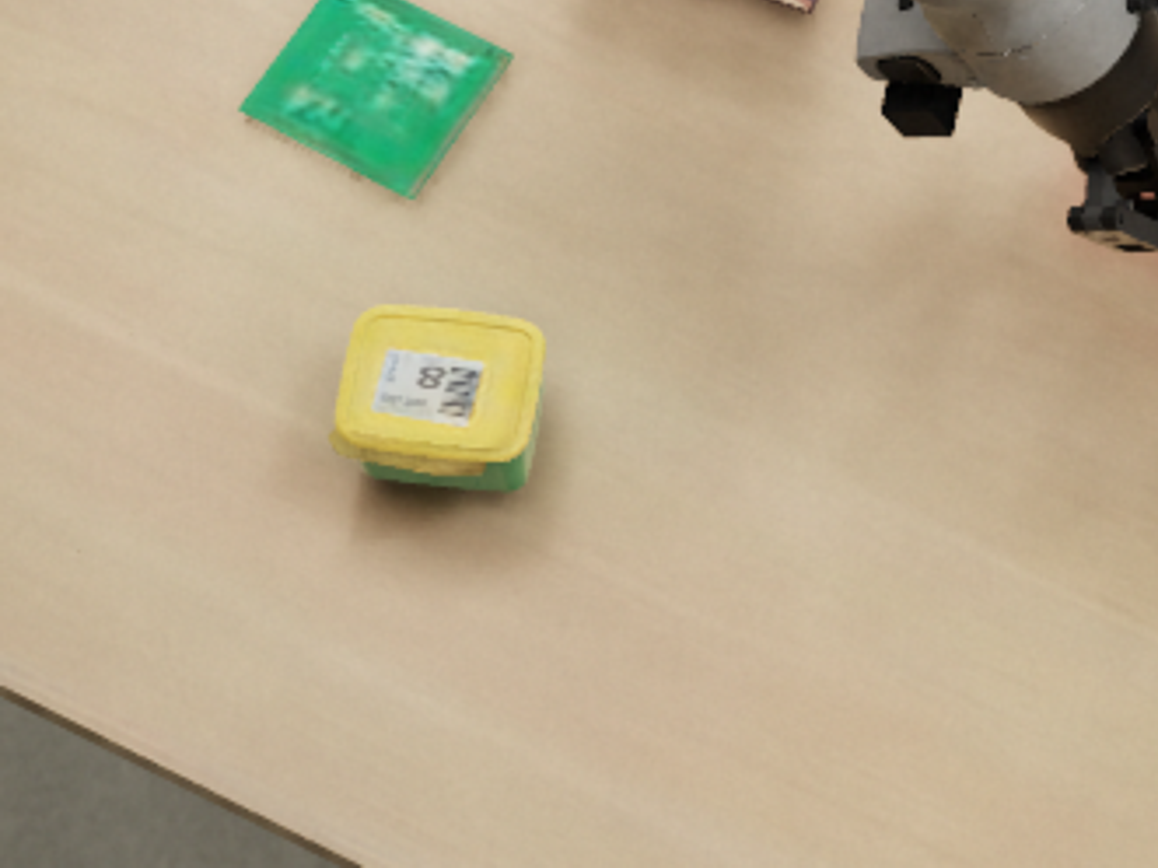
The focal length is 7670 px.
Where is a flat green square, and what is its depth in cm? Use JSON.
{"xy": [351, 64], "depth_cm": 369.2}
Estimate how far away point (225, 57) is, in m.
3.70
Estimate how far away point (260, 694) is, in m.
3.55
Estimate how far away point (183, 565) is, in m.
3.58
